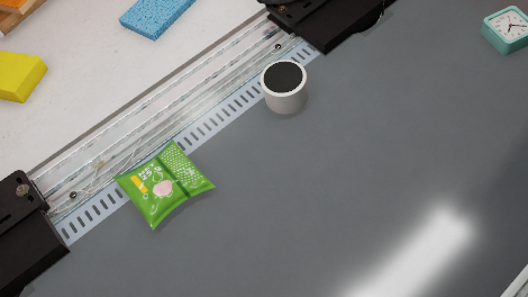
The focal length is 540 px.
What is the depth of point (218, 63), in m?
0.825
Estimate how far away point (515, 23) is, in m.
0.784
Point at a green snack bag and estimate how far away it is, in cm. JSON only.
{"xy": [149, 187], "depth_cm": 67.2}
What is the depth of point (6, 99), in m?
0.809
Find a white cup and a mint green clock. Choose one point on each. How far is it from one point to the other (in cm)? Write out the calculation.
White cup: at (290, 87), depth: about 71.6 cm
Mint green clock: at (498, 26), depth: about 78.3 cm
Difference in the image plane: about 30.9 cm
Depth difference = 78.3 - 71.6 = 6.7 cm
Distance = sqrt(difference in the image plane^2 + depth difference^2) = sqrt(30.9^2 + 6.7^2) = 31.6 cm
